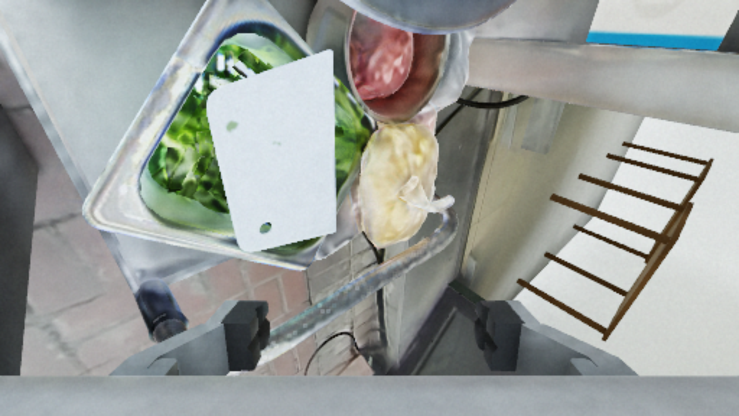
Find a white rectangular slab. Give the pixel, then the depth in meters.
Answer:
(282,174), 0.220 meters

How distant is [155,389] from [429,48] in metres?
0.309

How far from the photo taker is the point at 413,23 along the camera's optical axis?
0.421 ft

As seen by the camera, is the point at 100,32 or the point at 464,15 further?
the point at 100,32

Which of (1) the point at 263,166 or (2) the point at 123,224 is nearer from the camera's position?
(2) the point at 123,224

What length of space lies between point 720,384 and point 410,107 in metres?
0.261

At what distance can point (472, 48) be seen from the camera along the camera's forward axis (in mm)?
375

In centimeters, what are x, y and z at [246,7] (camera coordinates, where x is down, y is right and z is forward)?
(-10.8, -6.7, 16.5)

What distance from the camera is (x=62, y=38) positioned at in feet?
0.558

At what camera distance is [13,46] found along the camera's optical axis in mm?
157

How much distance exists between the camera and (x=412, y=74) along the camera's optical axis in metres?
0.302

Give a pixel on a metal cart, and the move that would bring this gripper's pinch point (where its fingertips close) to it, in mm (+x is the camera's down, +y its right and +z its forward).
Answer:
(420, 250), offset (3, 53, 201)

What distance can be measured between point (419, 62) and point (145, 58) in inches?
8.78

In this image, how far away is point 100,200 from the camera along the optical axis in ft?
0.511

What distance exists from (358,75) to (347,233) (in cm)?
14.6

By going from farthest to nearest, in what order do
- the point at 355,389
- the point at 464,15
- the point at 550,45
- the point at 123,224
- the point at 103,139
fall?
the point at 550,45 → the point at 103,139 → the point at 123,224 → the point at 464,15 → the point at 355,389

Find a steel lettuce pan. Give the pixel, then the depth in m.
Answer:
[119, 204], 0.162 m

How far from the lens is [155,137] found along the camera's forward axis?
161 mm

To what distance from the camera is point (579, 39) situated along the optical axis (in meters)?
0.313

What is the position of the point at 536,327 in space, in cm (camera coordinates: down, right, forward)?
(3.7, 5.2, 9.5)
